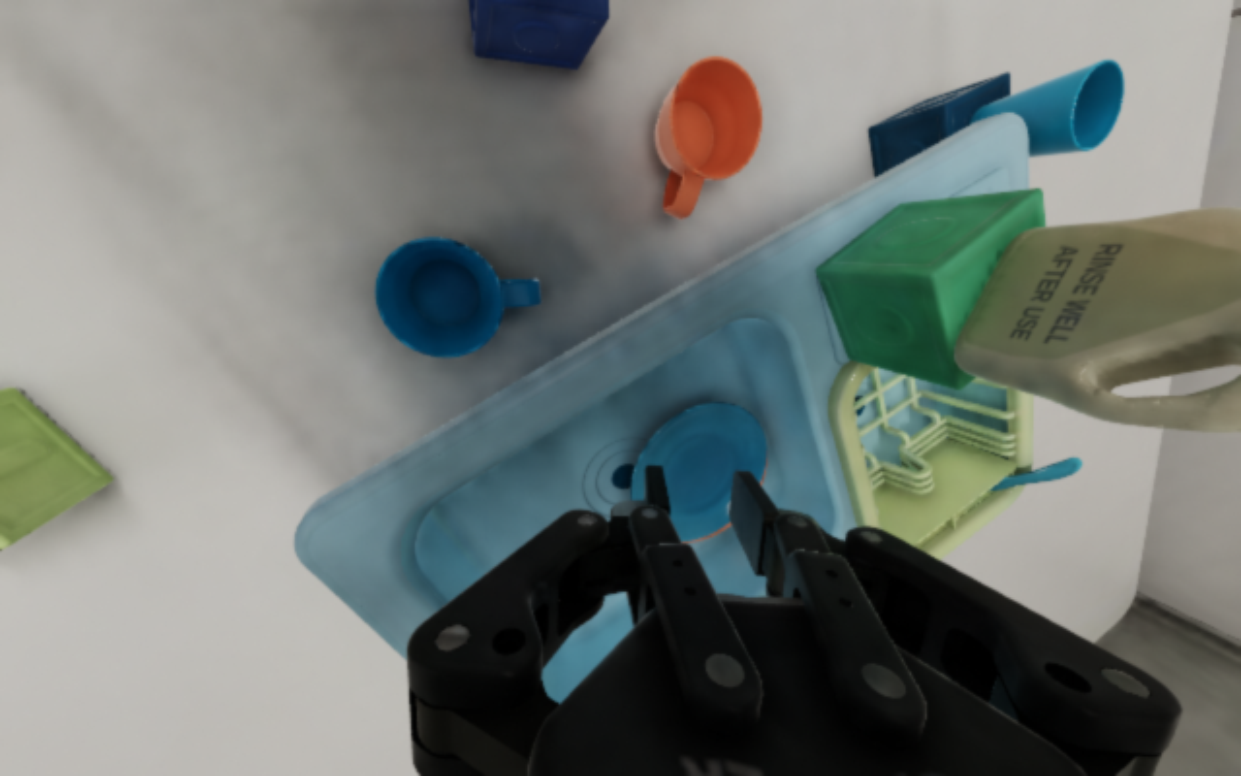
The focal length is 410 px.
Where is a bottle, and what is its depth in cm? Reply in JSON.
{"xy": [1104, 317], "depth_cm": 11.9}
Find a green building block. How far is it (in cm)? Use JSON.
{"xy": [896, 282], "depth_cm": 15.4}
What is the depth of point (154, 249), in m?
0.187
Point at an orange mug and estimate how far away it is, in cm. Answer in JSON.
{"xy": [700, 140], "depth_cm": 25.1}
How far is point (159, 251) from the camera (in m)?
0.187
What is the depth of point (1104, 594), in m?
0.690
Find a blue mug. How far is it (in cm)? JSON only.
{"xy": [433, 274], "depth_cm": 22.4}
